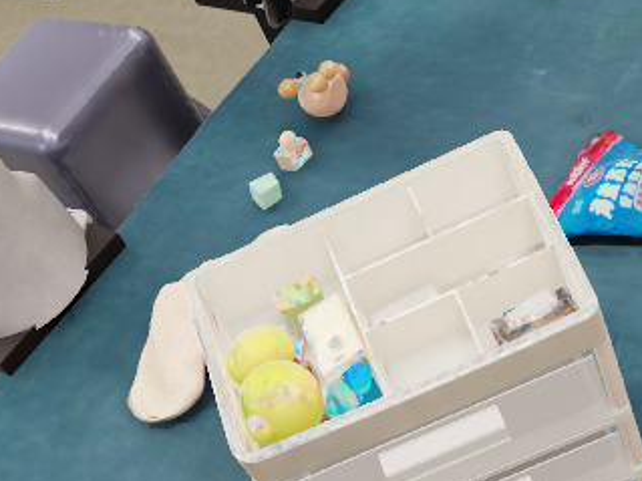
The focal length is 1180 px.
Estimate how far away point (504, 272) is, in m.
0.630
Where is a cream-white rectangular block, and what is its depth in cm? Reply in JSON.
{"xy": [331, 343], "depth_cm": 66.1}
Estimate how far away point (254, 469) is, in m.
0.629
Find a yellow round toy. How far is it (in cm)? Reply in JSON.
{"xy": [280, 381], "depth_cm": 61.5}
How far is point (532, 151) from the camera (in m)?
1.025
